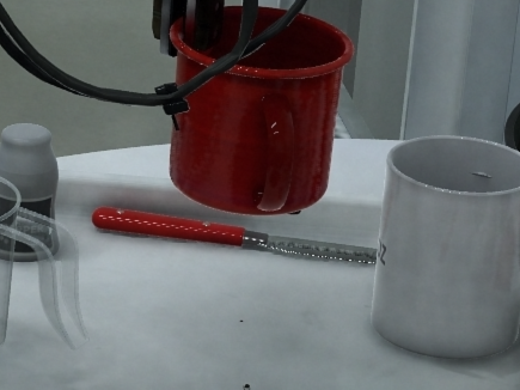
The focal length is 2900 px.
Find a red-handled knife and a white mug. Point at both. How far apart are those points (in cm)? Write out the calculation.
Red-handled knife: pixel (170, 225), depth ≈ 164.5 cm
White mug: pixel (466, 238), depth ≈ 150.6 cm
Difference across the image ≈ 15.9 cm
Depth difference = 164.5 - 150.6 = 13.9 cm
Total distance = √(difference across the image² + depth difference²) = √(15.9² + 13.9²) = 21.1 cm
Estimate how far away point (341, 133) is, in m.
2.838
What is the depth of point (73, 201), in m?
1.665
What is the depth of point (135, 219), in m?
1.647
